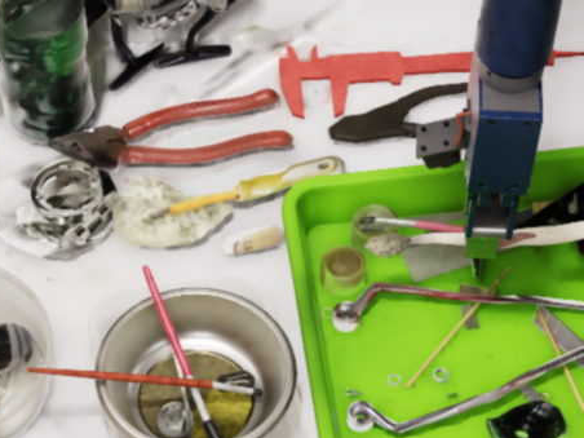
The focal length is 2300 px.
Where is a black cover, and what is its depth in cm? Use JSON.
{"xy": [517, 427], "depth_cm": 161.0}
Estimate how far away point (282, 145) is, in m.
1.764
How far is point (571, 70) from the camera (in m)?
1.813
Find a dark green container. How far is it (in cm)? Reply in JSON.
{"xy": [44, 58], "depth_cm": 169.1}
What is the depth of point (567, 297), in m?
1.687
